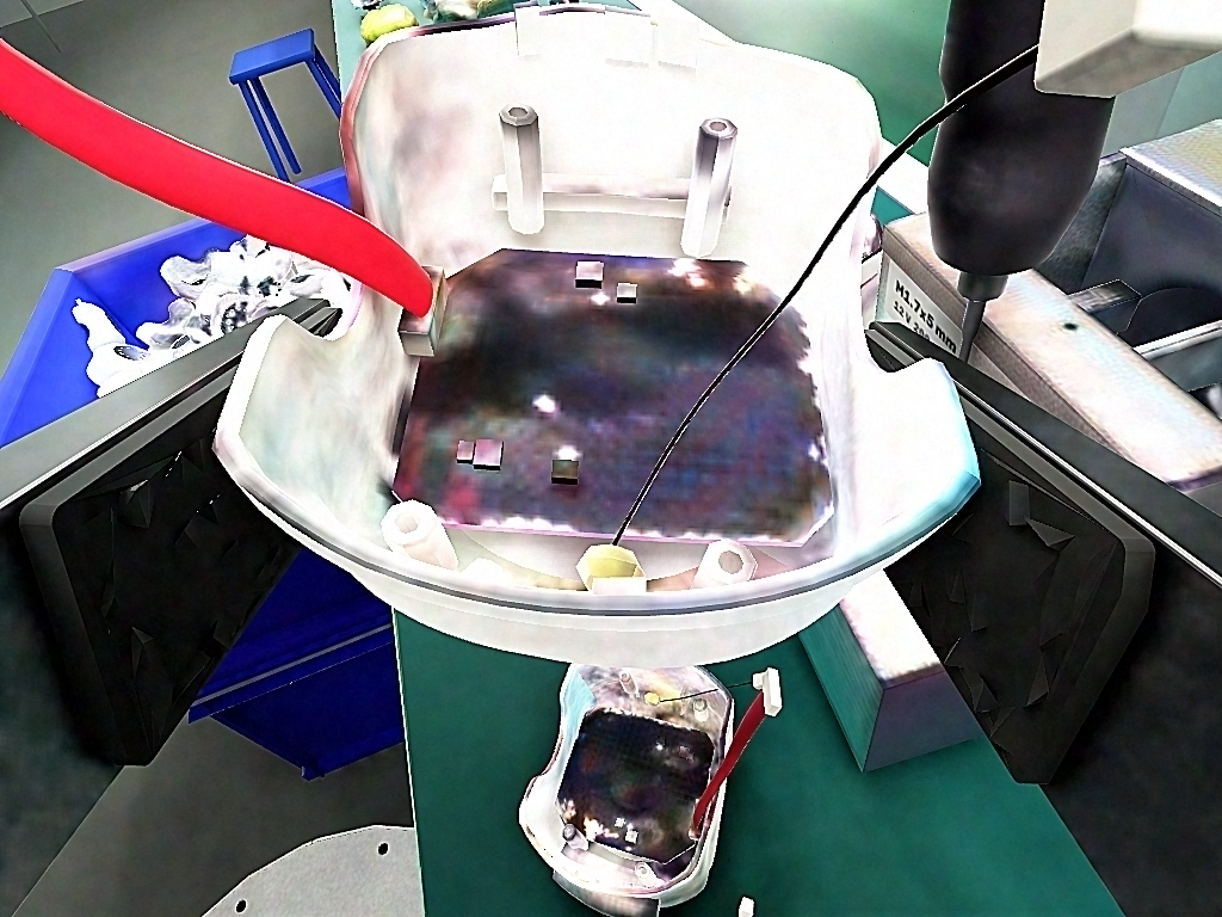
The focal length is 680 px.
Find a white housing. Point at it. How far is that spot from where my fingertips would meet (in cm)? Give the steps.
Where the fingertips would meet: at (599, 397), depth: about 9.2 cm
White housing: at (608, 801), depth: about 26.3 cm
Forward = object depth - fingertip depth = 26.3 - 9.2 = 17.1 cm
Right of the fingertips: about 0.0 cm
Down from the fingertips: about 14.1 cm
Straight-line distance = sqrt(forward^2 + right^2 + down^2) = sqrt(17.1^2 + 0.0^2 + 14.1^2) = 22.2 cm
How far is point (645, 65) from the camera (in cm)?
9.7
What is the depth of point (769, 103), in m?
0.096
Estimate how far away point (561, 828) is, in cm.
26.6
